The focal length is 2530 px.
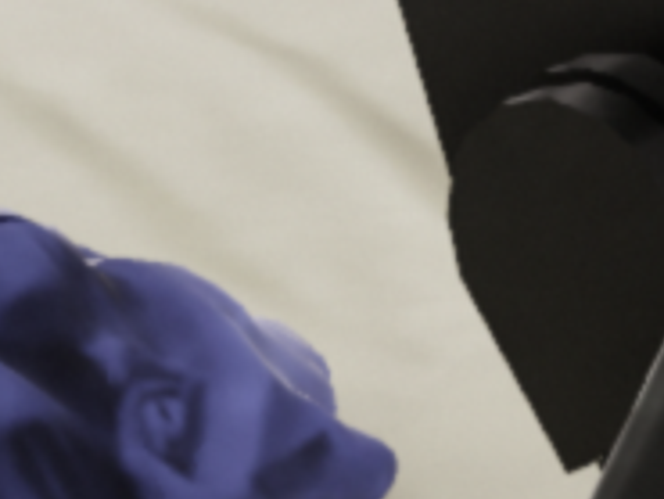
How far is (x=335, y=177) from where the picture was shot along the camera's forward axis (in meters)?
0.79

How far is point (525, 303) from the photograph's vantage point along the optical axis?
266 mm

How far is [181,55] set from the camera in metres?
0.99

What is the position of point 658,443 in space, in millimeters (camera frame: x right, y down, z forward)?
(25, 15, 195)

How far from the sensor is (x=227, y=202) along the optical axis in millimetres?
781

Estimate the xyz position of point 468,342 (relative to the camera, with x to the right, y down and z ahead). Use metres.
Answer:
(0.034, 0.023, 0.630)

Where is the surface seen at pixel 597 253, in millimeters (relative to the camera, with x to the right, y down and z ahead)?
(27, 0, 256)

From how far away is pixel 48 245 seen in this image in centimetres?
48.1

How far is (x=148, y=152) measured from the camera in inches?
33.53

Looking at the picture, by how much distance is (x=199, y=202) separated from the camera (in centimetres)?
78.5

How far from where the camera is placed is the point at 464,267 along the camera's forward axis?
0.889 ft

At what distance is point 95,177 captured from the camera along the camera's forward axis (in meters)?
0.83
